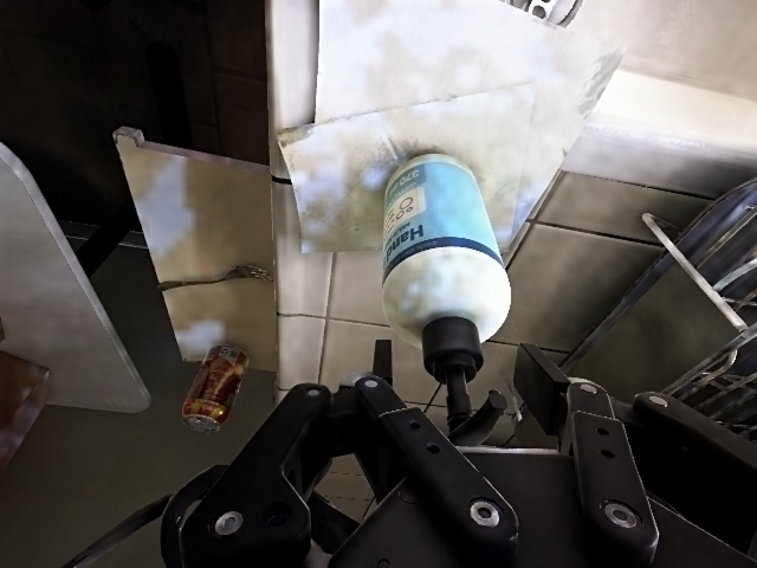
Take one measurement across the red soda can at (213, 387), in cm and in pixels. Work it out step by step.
Actual span ≈ 6.4 cm
Edge pixels: (194, 381), (236, 396)
Span in the image = sqrt((236 - 194)^2 + (396 - 381)^2) = 45 px
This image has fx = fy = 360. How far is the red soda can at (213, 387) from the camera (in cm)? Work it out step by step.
Depth = focal length * actual span / span in the image = 360 * 6.4 / 45 = 51.2 cm
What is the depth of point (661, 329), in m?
0.243
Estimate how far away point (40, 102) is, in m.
1.122
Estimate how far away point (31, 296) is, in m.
0.671
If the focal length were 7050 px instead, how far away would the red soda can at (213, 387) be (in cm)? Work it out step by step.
Depth = focal length * actual span / span in the image = 7050 * 6.4 / 45 = 1002.7 cm
